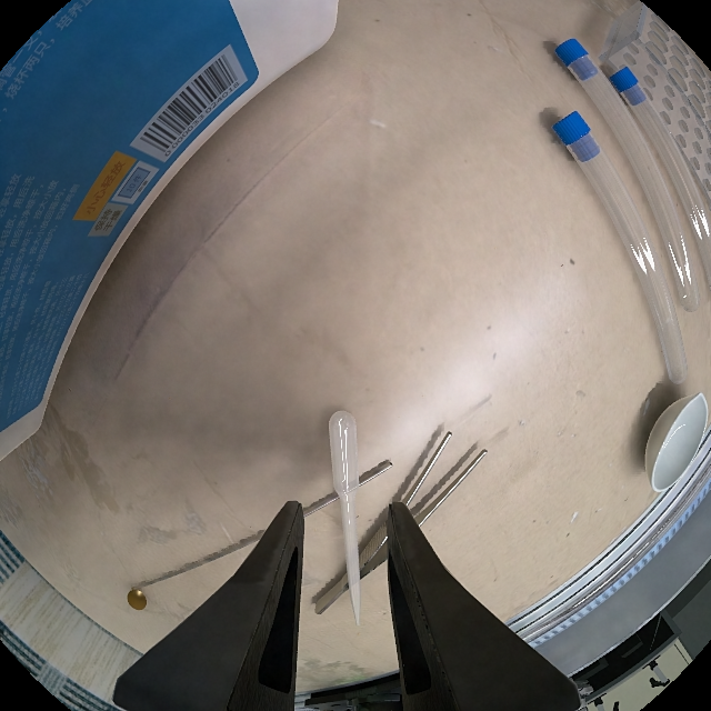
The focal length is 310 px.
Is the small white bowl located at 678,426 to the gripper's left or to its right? right
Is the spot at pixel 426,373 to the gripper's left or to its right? right
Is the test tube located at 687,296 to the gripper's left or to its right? right
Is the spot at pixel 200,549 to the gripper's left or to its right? left
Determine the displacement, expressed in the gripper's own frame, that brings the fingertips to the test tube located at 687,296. right: 18.8 centimeters, then up: 7.4 centimeters, then forward: 4.2 centimeters
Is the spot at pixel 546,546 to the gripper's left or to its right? right
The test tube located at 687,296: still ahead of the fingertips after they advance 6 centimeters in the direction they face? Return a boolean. false
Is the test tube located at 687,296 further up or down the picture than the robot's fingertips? up
